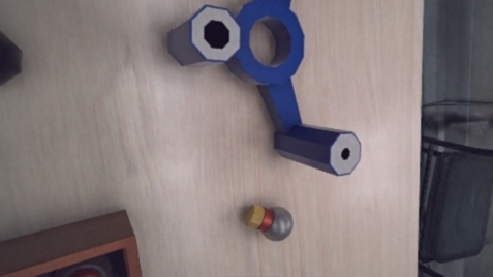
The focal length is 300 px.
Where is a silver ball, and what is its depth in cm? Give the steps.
Pixel: (277, 216)
Opposite edges: (270, 239), (281, 206)
Size in pixels = √((281 - 270)² + (239 - 206)²) = 35 px
True size ≈ 3.2 cm
Depth = focal length × true size / size in pixels = 300 × 3.2 / 35 = 27.4 cm
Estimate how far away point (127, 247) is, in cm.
19.5
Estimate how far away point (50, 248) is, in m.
0.186
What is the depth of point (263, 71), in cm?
26.0
